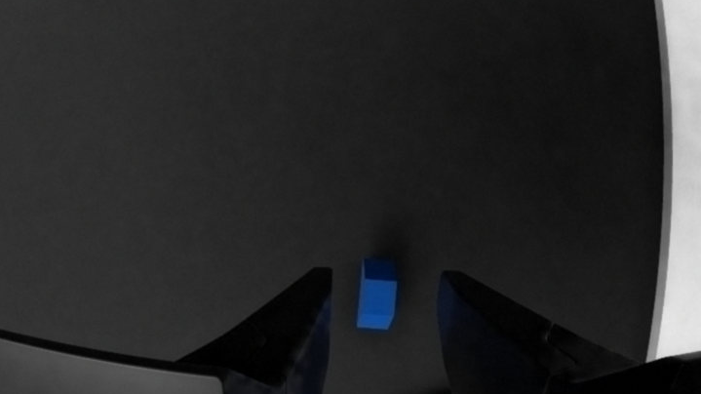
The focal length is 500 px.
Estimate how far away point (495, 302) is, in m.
0.084
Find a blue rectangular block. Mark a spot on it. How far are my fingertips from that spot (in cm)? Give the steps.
Where the fingertips would meet: pixel (385, 291), depth: about 10.9 cm
Blue rectangular block: pixel (374, 293), depth: about 13.3 cm
Ahead = object depth - fingertip depth = 13.3 - 10.9 = 2.4 cm
Right of the fingertips: about 0.0 cm
Down from the fingertips: about 0.7 cm
Distance = sqrt(ahead^2 + right^2 + down^2) = sqrt(2.4^2 + 0.0^2 + 0.7^2) = 2.5 cm
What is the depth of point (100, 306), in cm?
15.6
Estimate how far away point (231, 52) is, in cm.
17.6
